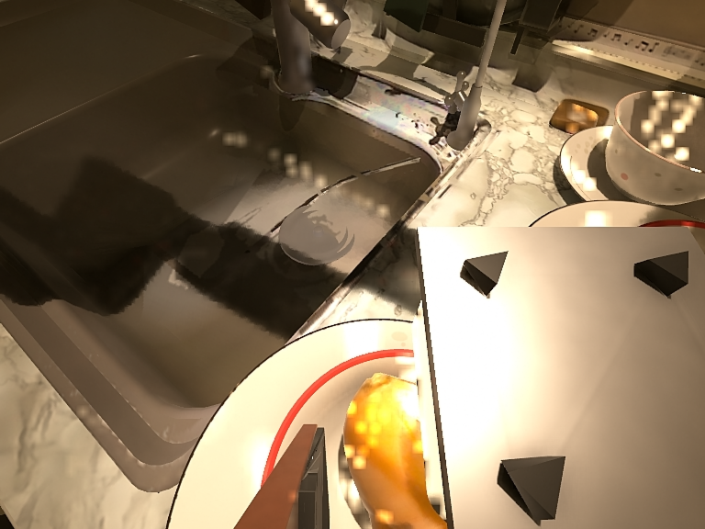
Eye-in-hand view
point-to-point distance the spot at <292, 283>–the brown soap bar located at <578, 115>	15 inches.
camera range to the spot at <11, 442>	8 inches.
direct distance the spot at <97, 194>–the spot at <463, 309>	24 inches.
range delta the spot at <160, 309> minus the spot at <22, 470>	9 inches.
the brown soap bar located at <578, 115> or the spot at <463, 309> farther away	The brown soap bar located at <578, 115>.
